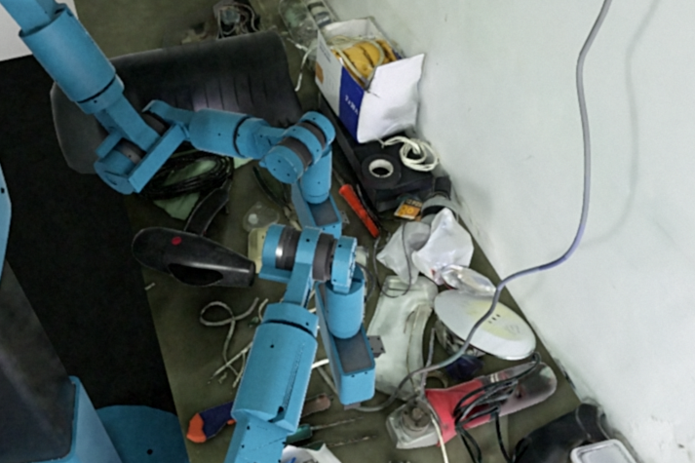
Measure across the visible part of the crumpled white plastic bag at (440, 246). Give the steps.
Physical size ≈ 12.0 cm
Edges: (406, 252), (471, 241)
Apparent size = √((471 − 406)² + (252 − 241)²) = 66 px
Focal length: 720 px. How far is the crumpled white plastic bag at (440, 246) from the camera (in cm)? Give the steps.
Distance = focal length × physical size ÷ apparent size = 720 × 12.0 ÷ 66 = 130.9 cm
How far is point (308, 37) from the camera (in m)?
1.77
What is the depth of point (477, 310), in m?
1.27
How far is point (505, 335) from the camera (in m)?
1.22
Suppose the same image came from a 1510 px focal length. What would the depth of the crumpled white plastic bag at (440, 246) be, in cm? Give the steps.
Distance = focal length × physical size ÷ apparent size = 1510 × 12.0 ÷ 66 = 274.5 cm
